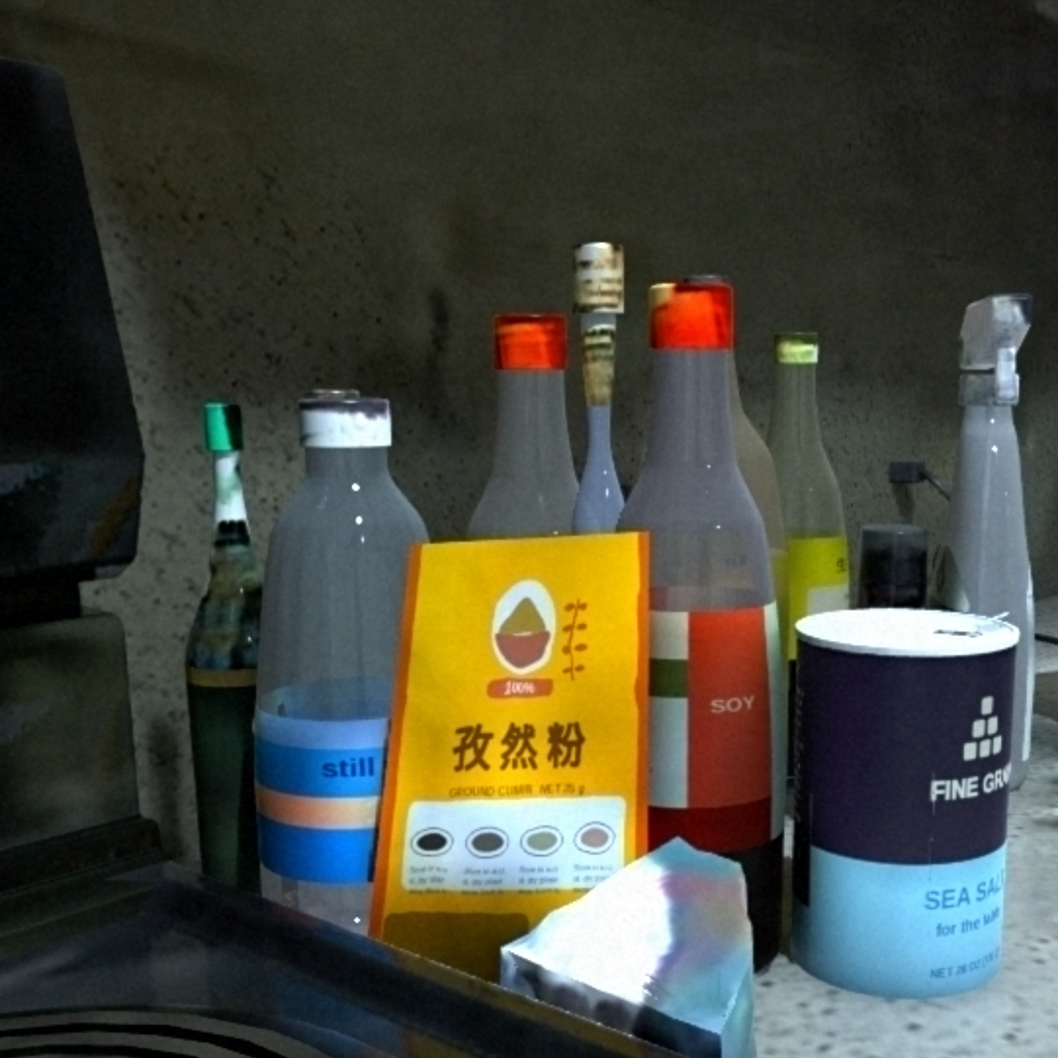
I'd like to know the width of the salt canister. (in cm) A rough figure will do.
Answer: 8 centimetres
How long is the salt canister in actual size? (in cm) A rough figure will do.
Answer: 15 centimetres
Guess how far the spray bottle at pixel (996, 562) is from the lens. (in cm) A rough figure will do.
Answer: 75 centimetres
So how far away from us is the salt canister in this picture? (in cm) A rough figure will do.
Answer: 51 centimetres
